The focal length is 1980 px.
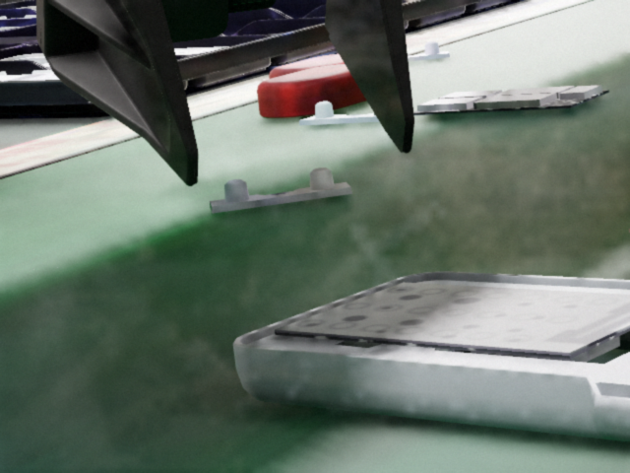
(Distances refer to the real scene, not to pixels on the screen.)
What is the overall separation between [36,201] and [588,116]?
192 mm

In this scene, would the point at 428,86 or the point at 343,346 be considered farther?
the point at 428,86

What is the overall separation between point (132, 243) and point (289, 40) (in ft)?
1.512

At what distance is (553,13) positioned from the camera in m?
1.146

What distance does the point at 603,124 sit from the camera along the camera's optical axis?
0.660m

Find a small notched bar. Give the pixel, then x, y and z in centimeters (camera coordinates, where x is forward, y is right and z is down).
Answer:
[320,177], at (57.1, 0.2, -1.7)

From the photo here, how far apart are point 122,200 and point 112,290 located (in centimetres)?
14.4

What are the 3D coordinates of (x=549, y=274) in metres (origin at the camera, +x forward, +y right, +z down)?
(0.435, 0.052, 0.008)

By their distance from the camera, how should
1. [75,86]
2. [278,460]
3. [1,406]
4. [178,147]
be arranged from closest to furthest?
[278,460]
[1,406]
[178,147]
[75,86]

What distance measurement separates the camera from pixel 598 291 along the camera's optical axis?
36.4 cm

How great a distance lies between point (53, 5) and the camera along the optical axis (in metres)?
0.596

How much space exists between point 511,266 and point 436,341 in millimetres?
118

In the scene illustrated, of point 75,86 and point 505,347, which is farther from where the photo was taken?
point 75,86

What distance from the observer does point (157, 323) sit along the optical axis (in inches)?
16.97

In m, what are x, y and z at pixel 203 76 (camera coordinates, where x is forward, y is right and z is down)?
(0.909, -0.051, -0.074)

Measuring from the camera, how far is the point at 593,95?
71.9 cm

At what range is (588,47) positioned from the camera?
0.922m

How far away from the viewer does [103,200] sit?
621 millimetres
